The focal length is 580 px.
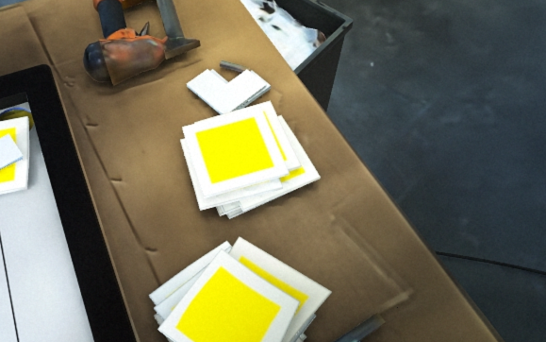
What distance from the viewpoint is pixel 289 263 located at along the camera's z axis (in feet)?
2.12

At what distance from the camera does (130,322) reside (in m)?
0.54

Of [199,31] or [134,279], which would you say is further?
[199,31]

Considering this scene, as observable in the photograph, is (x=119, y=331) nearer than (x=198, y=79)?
Yes

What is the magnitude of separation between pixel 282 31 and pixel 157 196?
630 mm

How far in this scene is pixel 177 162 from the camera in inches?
28.32

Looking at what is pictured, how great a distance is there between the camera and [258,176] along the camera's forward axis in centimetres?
65.9

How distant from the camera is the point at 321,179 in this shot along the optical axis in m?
0.71

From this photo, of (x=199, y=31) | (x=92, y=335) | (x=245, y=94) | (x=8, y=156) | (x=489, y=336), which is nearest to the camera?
(x=92, y=335)

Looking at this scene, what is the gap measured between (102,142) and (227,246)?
0.775ft

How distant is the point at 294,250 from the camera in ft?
2.15

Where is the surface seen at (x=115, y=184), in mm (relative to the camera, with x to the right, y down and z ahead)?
(-191, 17, 700)

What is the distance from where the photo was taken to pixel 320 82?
1.26 meters

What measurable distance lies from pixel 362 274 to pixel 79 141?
390 millimetres

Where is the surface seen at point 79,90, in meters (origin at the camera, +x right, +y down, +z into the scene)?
(-0.262, -0.109, 0.783)

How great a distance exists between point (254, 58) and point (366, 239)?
0.31 meters

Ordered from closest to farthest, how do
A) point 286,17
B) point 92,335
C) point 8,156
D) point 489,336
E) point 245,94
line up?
1. point 92,335
2. point 489,336
3. point 8,156
4. point 245,94
5. point 286,17

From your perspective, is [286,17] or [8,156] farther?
[286,17]

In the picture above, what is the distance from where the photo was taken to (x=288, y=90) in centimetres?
79.0

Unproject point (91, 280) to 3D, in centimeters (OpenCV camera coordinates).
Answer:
(-17.8, 10.7, 56.4)

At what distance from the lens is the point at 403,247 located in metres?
0.66

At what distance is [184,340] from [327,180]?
0.899 feet

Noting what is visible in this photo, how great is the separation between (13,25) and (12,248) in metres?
0.40
